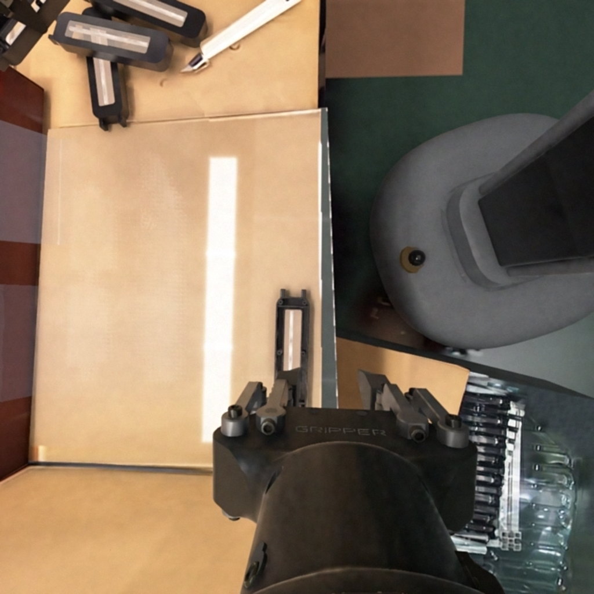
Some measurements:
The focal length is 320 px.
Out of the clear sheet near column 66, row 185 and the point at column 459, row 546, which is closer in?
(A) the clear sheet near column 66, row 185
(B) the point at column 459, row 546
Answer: A
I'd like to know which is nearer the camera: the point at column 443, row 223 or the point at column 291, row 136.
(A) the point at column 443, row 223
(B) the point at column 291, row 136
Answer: B
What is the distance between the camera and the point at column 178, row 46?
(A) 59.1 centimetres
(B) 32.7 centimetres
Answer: B
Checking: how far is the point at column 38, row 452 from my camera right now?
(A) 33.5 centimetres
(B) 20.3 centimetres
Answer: A
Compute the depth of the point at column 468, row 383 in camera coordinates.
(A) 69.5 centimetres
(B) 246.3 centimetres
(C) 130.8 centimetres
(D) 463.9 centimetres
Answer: A
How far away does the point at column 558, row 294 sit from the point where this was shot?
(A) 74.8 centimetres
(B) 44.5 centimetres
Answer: A
